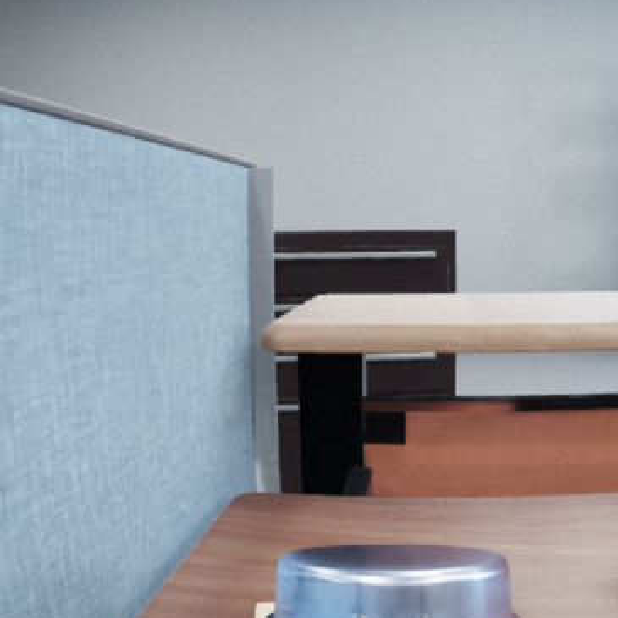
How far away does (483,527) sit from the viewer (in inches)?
14.49

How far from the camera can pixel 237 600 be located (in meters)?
0.30

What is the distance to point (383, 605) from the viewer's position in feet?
0.66

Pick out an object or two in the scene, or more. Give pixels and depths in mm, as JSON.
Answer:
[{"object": "silver metal pan", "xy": [346, 579], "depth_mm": 206}]

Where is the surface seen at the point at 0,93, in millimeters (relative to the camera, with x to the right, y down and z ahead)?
(-111, -73, 210)

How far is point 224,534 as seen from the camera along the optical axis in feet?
1.23

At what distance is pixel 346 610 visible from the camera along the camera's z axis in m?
0.20

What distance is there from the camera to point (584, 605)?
27.1 cm

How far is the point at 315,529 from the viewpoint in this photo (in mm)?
380

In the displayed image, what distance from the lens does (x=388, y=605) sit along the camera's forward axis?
0.20m

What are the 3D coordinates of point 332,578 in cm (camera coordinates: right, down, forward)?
(0.6, 9.0, 20.9)

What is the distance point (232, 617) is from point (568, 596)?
0.518 ft
